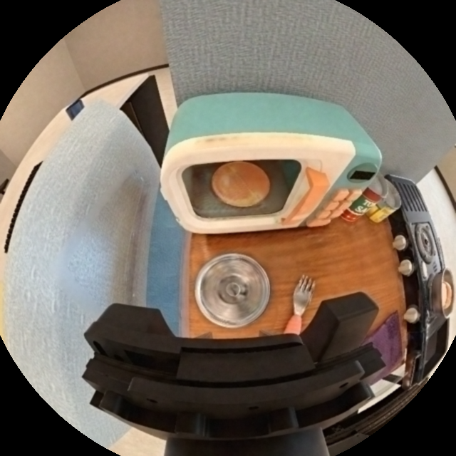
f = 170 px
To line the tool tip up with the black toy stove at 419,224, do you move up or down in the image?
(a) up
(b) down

(a)

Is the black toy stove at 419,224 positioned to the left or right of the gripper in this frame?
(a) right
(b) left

(a)

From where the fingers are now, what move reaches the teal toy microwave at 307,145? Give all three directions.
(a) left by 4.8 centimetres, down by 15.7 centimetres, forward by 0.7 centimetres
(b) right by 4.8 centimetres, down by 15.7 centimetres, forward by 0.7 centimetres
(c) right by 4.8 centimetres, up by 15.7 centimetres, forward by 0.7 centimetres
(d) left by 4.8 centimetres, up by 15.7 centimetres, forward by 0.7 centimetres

(c)

